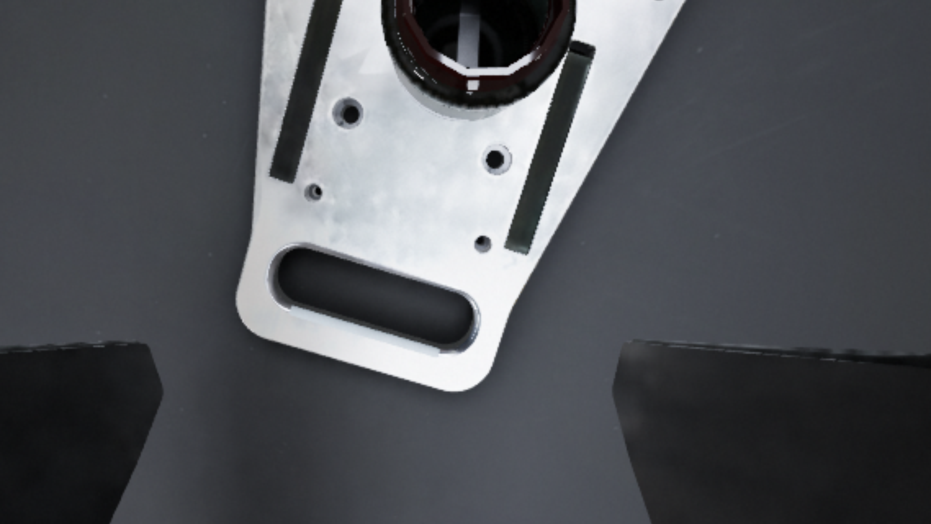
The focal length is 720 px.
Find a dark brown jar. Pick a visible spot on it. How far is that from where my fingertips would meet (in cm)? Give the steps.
Where the fingertips would meet: at (387, 364), depth ≈ 11.6 cm
Dark brown jar: at (460, 35), depth ≈ 31.3 cm
Ahead = object depth − fingertip depth = 31.3 − 11.6 = 19.7 cm
Right of the fingertips ≈ 2.1 cm
Down from the fingertips ≈ -12.1 cm
Straight-line distance = √(ahead² + right² + down²) = √(19.7² + 2.1² + (-12.1)²) = 23.2 cm
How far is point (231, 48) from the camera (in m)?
0.334
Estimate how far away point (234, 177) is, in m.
0.345
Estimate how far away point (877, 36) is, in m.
0.335
